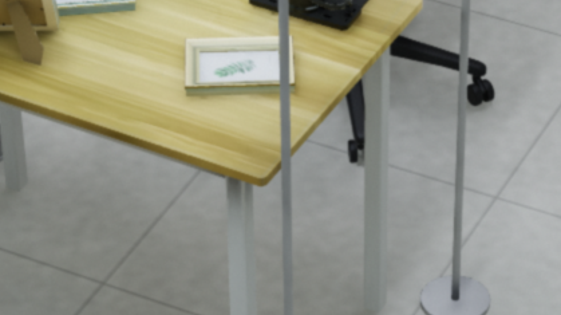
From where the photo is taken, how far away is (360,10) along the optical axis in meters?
4.622

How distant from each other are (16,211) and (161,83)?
993 millimetres

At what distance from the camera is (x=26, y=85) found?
4.484m

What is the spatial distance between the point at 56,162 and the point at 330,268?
679 mm

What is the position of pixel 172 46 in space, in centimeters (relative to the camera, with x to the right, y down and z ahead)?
(-19.2, -19.7, 456.9)

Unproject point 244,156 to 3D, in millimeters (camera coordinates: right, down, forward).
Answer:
(-61, -2, 4318)

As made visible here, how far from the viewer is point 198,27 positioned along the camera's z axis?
4.613 m

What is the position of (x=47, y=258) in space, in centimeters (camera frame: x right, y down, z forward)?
(-47.5, 20.5, 526.2)

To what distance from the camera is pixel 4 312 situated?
5132 millimetres

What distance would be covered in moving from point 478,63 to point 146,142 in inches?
56.05

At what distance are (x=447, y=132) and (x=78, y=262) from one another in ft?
2.883

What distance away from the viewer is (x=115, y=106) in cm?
443.2

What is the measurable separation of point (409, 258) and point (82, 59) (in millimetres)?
1005

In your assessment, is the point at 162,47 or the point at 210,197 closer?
the point at 162,47

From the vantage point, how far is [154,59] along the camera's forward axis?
4.538 meters

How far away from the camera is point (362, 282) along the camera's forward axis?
518.9 cm

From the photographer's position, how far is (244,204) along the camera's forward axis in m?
4.367

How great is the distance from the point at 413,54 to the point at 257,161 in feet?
4.459

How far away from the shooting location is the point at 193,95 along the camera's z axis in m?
4.452
